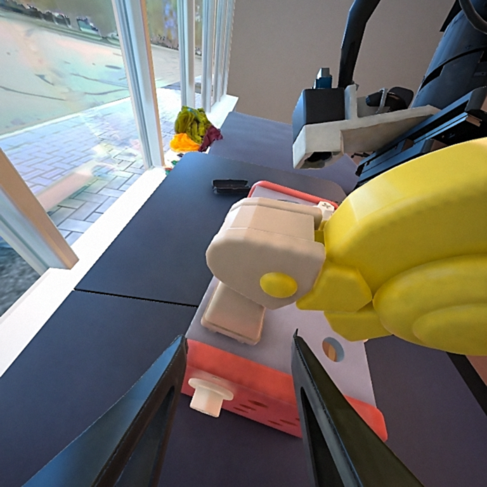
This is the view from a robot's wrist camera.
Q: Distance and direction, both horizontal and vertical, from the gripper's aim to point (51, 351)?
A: left 228 millimetres; down 125 millimetres
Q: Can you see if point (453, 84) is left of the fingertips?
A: no
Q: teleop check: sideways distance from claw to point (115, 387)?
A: left 143 millimetres
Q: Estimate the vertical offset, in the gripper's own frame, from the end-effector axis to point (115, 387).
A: down 150 millimetres
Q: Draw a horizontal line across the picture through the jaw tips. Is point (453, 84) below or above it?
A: above
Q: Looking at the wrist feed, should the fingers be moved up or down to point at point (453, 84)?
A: up
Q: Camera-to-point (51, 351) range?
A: 220 millimetres
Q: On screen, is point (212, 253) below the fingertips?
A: no
